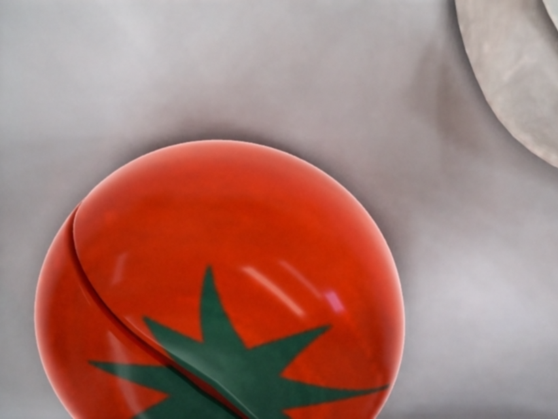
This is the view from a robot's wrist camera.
Question: What distance is the surface at (352,200) from the robot's fingertips? (Unit: inches)
Answer: The gap is 1.1 inches.

Question: State the up/down offset of the surface at (379,16) from the gripper's pointing line in the gripper's own frame. (Unit: inches)
Answer: Looks like 1.7 inches up.

Question: How far does the arm still need to advance before the fingertips are even with the surface at (379,16)? (Unit: inches)
Answer: Approx. 1.5 inches.

Question: fingertips to the surface at (163,149), full move in tool frame pls
(Unit: inches)
Answer: Should be 0.8 inches to the left, 1.0 inches up and 0.9 inches forward.

Question: Checking alignment with the surface at (379,16): does the arm go left or right?
Answer: Right for the surface at (379,16).

